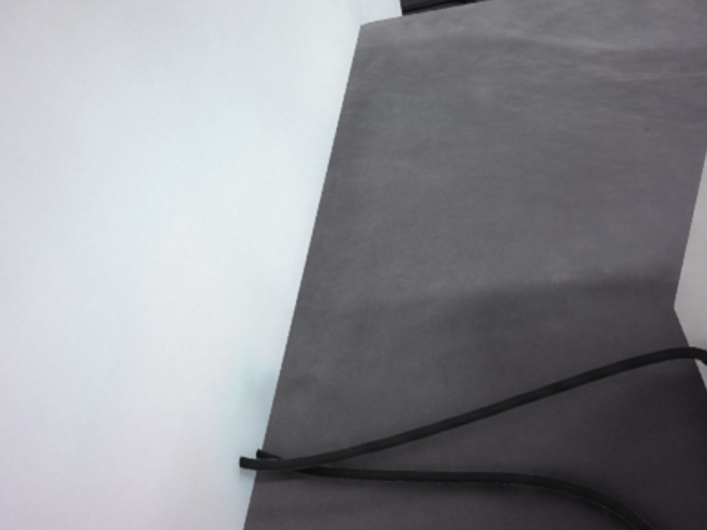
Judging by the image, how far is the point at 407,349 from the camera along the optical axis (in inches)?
15.25

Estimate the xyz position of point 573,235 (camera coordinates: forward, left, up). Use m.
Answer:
(0.429, -0.160, 0.021)

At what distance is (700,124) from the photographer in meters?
0.491

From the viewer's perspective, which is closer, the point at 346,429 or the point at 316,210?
the point at 346,429

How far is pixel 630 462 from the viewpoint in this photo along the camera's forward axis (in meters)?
0.298

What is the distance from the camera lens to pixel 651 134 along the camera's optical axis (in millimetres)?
496

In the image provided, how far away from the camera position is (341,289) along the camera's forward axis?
0.444 metres

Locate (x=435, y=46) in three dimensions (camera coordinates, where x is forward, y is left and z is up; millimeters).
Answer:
(723, -99, 263)

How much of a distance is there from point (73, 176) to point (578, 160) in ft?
1.316

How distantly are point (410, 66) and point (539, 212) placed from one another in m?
0.318

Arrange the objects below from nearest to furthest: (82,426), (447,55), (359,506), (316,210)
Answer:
(82,426) → (359,506) → (316,210) → (447,55)

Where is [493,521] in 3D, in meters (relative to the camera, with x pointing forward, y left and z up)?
(0.292, -0.070, -0.128)

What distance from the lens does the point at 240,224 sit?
0.362 metres

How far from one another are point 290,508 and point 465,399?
0.116 meters

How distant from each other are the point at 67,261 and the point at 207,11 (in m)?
0.199

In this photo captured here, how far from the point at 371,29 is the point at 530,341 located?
0.581 metres

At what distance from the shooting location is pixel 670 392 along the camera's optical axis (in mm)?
321

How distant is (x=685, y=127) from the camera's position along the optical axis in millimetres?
493

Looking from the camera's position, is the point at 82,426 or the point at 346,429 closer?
the point at 82,426

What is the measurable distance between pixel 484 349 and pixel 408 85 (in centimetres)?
38.6

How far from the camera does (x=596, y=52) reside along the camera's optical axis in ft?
2.040

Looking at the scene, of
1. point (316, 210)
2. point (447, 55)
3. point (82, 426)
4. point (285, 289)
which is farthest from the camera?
point (447, 55)

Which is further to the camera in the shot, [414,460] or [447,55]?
[447,55]
